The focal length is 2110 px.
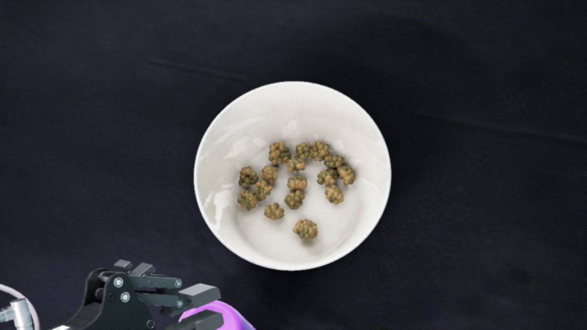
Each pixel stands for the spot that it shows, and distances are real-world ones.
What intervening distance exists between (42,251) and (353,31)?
0.270m

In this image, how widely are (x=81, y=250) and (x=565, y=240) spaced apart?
13.21 inches

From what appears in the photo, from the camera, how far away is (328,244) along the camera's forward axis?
1.453m

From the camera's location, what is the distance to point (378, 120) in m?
1.487

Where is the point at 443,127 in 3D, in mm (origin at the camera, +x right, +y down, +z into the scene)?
(106, -26, 1483)

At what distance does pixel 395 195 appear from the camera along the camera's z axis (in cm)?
147.0

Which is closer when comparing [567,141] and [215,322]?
[215,322]

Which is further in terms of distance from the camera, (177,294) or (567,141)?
(567,141)

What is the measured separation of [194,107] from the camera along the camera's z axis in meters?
1.496

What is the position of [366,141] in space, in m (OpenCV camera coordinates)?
(0.049, -0.016, 1.430)

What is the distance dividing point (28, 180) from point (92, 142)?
0.171 feet

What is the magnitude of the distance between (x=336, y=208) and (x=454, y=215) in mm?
82

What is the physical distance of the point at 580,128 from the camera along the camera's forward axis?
58.21 inches

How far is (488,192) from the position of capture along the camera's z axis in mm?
1468

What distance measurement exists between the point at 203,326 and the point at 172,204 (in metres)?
0.209

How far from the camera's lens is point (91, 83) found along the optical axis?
4.939ft

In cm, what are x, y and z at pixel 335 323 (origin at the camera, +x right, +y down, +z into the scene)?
(2.9, 10.9, 144.5)

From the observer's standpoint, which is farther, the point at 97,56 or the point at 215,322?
the point at 97,56

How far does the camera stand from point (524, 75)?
58.74 inches

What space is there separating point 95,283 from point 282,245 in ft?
0.743

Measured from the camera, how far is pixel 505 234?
1458mm
